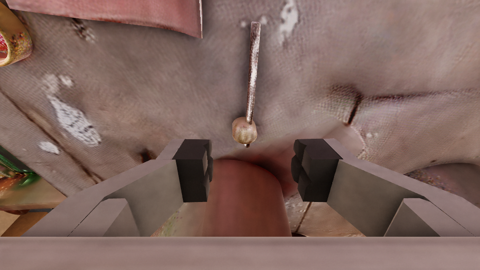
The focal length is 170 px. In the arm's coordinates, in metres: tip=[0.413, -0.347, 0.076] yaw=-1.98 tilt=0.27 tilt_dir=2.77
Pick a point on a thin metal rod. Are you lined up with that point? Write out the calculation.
Thin metal rod: pixel (243, 130)
Spot straight below the gripper: (247, 98)
Gap right in the image ~ -0.003 m
Gap up in the image ~ -0.019 m
Image right, in the arm's axes = (cos(yaw), sin(yaw)) = (cos(-1.98), sin(-1.98)) = (-0.398, -0.917)
Image up, in the arm's axes = (-sin(yaw), cos(yaw)) = (0.917, -0.398)
Move = gap right * image right + gap up * image up = -0.003 * (-0.398, -0.917) + (-0.019) * (0.917, -0.398) = (-0.016, 0.010) m
New position = tip + move = (0.413, -0.347) + (-0.016, 0.010) = (0.397, -0.337) m
Distance to move = sqrt((-0.016)**2 + 0.010**2) = 0.019 m
Lined up (within 0.02 m)? 0.019 < 0.02, so yes
